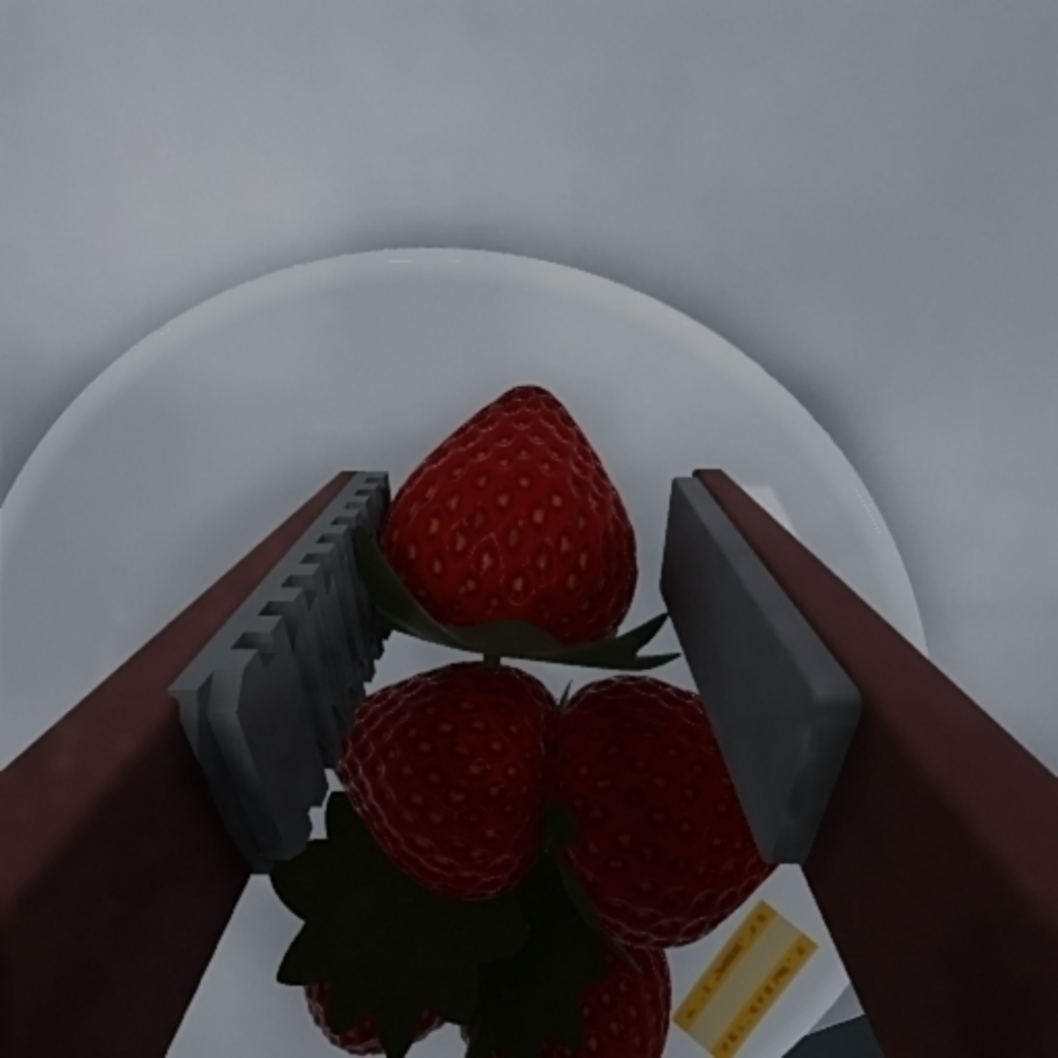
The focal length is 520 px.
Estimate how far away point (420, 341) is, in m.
0.077
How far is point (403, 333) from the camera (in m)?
0.077
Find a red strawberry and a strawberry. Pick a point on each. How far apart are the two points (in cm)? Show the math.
Red strawberry: pixel (463, 542), depth ≈ 5.7 cm
Strawberry: pixel (672, 786), depth ≈ 6.3 cm
Offset in the image plane ≈ 3.9 cm
Depth offset = 6.3 - 5.7 = 0.6 cm
Distance = √(offset in the image plane² + depth offset²) = √(3.9² + 0.6²) = 3.9 cm
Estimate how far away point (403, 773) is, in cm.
6.7
